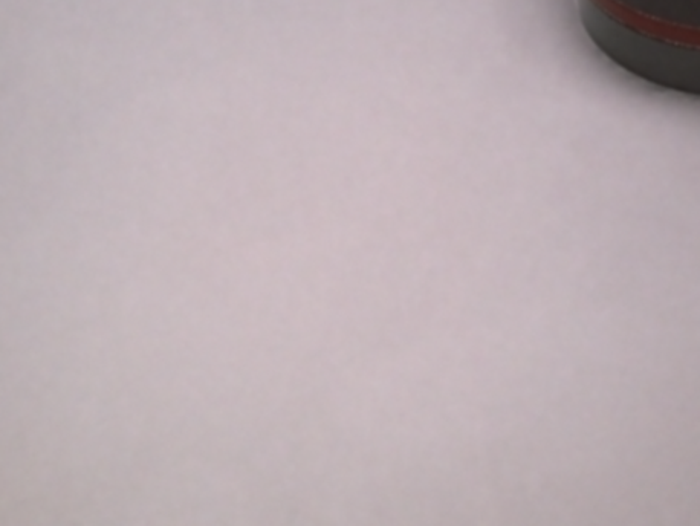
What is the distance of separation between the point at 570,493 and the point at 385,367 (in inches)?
1.20

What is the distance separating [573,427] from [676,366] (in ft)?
0.051

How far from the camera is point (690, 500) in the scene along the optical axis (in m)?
0.136

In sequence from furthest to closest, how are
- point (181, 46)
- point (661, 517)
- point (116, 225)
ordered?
point (181, 46) → point (116, 225) → point (661, 517)

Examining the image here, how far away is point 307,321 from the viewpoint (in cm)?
16.3

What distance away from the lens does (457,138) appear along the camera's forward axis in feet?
0.577

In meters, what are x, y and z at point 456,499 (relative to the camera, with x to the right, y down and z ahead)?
(0.013, 0.029, 0.143)

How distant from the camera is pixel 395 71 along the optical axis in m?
0.187

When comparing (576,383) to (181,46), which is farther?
(181,46)

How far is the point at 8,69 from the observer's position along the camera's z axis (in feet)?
0.688

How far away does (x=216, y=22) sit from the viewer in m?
0.204

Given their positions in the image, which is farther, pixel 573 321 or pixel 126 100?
pixel 126 100

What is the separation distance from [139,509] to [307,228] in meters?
0.048

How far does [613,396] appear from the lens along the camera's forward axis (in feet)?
0.477

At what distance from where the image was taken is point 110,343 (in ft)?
0.552

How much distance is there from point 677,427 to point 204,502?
6.2cm

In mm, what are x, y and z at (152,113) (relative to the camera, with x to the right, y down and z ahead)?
(-34, -26, 194)

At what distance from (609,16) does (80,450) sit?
10.0 centimetres

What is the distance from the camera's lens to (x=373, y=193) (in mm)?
173

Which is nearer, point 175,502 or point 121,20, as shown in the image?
point 175,502

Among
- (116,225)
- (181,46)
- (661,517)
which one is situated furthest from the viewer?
(181,46)

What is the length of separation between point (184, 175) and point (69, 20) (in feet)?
0.168

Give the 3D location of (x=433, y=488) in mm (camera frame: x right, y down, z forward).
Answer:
(11, 28, 144)
